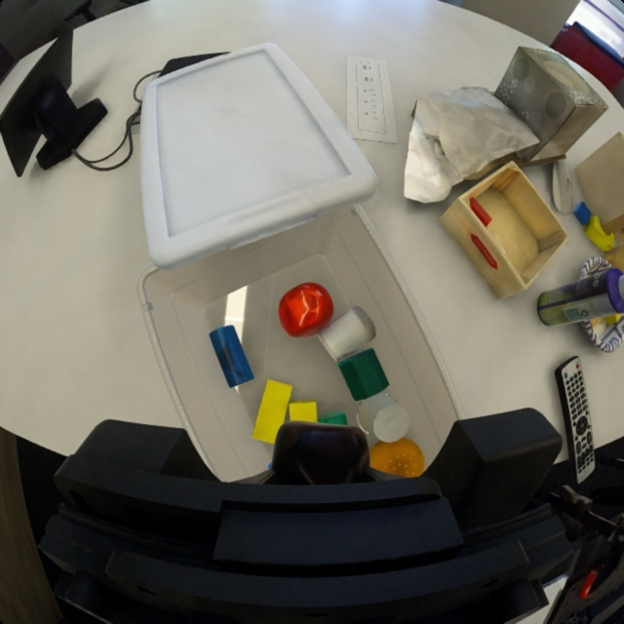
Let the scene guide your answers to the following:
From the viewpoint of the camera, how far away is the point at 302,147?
248 millimetres

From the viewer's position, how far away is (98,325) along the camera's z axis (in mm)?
330

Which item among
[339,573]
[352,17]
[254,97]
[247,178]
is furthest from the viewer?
[352,17]

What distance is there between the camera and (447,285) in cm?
34.3

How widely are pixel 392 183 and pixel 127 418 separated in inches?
17.88

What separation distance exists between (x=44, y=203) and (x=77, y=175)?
0.08m

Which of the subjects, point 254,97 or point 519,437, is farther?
point 254,97

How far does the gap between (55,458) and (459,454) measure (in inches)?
67.68

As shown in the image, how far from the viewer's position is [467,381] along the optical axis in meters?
0.33

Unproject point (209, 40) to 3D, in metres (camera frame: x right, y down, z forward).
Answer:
(-0.213, -0.561, 0.420)

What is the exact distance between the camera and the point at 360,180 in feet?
0.75

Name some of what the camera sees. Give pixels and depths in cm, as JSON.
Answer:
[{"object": "crumpled sheet", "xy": [446, 156], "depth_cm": 32.7}, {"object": "remote control", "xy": [571, 389], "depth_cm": 30.3}, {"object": "white container lid", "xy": [248, 162], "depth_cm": 24.5}, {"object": "silver tissue box", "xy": [551, 109], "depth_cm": 23.3}, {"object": "wooden box", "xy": [531, 217], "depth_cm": 33.6}]

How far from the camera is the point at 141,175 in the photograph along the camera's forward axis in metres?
0.24

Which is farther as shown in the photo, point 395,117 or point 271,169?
point 395,117

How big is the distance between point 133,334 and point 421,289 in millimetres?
356

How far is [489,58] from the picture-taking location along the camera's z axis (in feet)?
1.42

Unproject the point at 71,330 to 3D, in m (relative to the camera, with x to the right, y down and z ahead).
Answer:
(-0.334, 0.025, 0.328)

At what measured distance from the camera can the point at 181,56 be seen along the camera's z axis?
0.41 meters
